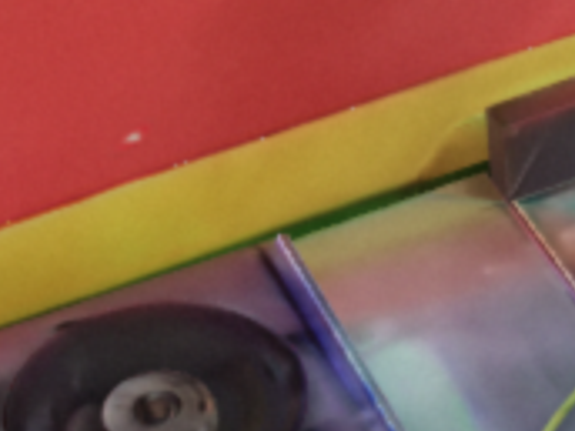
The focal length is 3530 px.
The estimated depth of pixel <372, 192> from the camera is 10 feet.
The z-distance from the camera to pixel <28, 292> is 10 feet.
The estimated depth of pixel <362, 198> from the camera is 10 feet.
In camera coordinates, pixel <446, 21> has a depth of 10 feet.
Looking through the camera, pixel <449, 175> is about 10 feet away.
From where the picture was taken, pixel <239, 215> is about 10 feet away.
